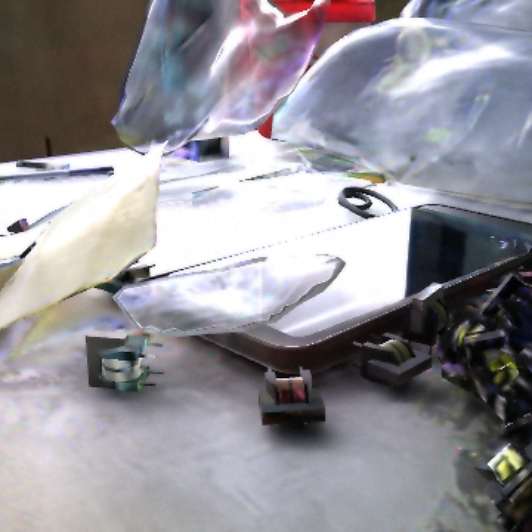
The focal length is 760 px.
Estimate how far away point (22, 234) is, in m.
0.271
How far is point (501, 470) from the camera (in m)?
0.159
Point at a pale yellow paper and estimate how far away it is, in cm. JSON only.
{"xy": [92, 231], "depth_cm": 22.9}
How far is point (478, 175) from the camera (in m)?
0.410
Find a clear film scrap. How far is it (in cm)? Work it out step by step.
Pixel: (266, 293)
Opposite edges: (128, 320), (336, 276)
Apparent size = √((336 - 128)² + (320 - 276)²) = 213 px
True size ≈ 6.2 cm
Distance = focal length · true size / apparent size = 760 · 6.2 / 213 = 22.1 cm
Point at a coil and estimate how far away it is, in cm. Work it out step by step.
Pixel: (114, 359)
Opposite edges: (124, 332), (124, 391)
Apparent size = 391 - 332 = 59 px
True size ≈ 1.5 cm
Distance = focal length · true size / apparent size = 760 · 1.5 / 59 = 19.3 cm
